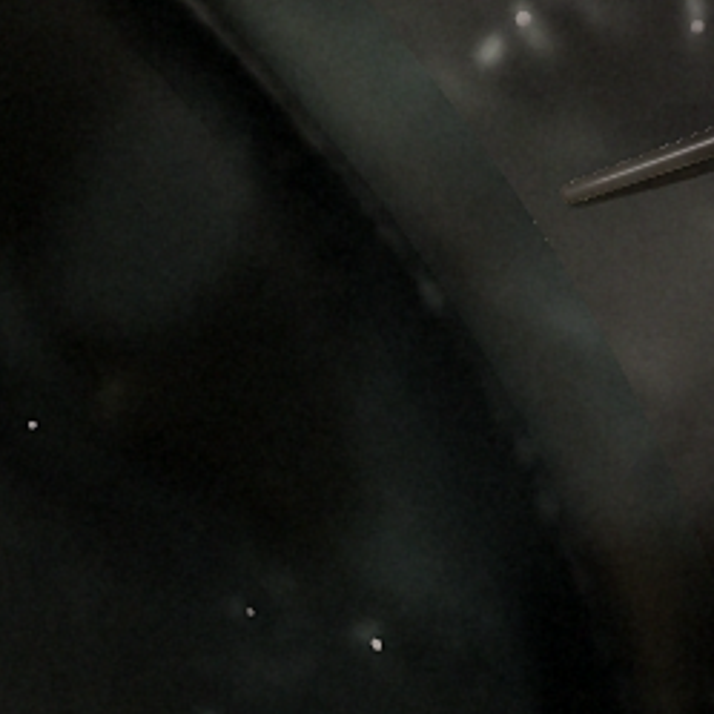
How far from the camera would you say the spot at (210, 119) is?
around 30.4 cm
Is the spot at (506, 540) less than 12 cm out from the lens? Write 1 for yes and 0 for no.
0
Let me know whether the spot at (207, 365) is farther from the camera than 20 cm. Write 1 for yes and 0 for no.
1
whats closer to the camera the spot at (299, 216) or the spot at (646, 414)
the spot at (646, 414)
